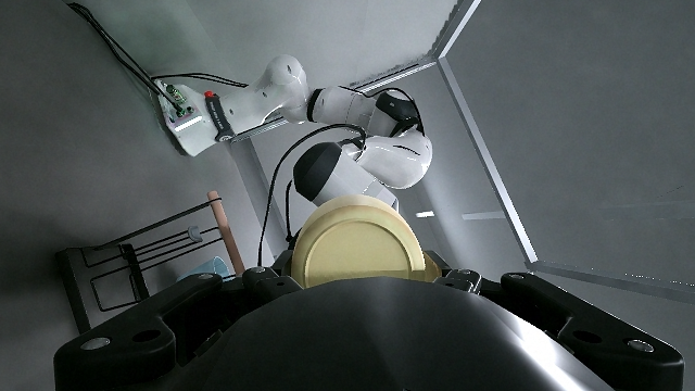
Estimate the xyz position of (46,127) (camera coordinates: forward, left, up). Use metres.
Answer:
(0.471, 0.419, 0.094)

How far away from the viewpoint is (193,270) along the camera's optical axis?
63.6 cm

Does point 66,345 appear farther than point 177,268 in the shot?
No

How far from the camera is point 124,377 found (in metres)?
0.074

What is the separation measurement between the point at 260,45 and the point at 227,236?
0.825 meters

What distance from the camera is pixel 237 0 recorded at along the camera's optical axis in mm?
862

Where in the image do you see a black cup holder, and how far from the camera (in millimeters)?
(80, 308), 390 millimeters

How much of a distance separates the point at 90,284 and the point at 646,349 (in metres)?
0.521

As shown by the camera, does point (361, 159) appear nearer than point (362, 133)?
No

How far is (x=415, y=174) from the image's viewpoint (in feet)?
2.286

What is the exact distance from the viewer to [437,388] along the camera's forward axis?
0.024m

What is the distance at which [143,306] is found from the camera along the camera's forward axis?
0.097 metres

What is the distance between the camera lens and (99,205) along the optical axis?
20.25 inches

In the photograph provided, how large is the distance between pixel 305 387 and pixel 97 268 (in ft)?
1.809

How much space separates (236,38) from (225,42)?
0.113 feet

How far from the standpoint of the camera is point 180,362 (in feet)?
0.339

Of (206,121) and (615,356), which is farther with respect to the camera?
(206,121)

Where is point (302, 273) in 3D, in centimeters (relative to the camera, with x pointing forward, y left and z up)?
(13.9, 1.9, -3.2)
